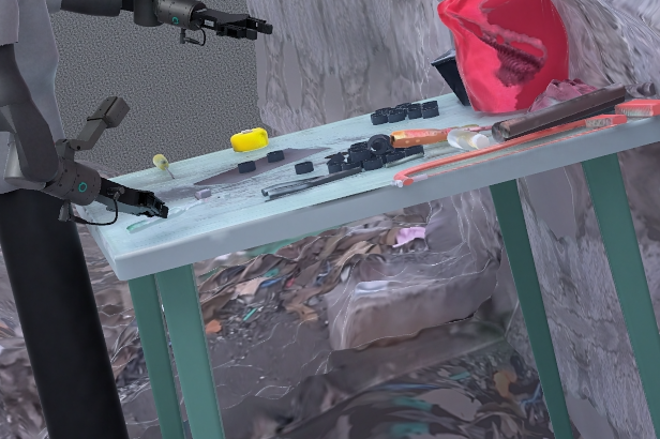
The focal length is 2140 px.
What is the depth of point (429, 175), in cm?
311.3
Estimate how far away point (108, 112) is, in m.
3.062
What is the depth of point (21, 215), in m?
3.468
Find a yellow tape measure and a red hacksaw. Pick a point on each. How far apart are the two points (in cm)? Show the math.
Yellow tape measure: pixel (238, 142), depth ≈ 384.3 cm
Red hacksaw: pixel (620, 108), depth ≈ 323.6 cm
Offset across the image ≈ 58.2 cm
Depth offset = 384.3 − 323.6 = 60.7 cm
Distance = √(offset across the image² + depth offset²) = √(58.2² + 60.7²) = 84.1 cm
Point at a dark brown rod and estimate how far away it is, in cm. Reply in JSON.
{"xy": [541, 116], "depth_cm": 319.4}
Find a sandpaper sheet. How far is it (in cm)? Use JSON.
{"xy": [234, 176], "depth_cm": 357.3}
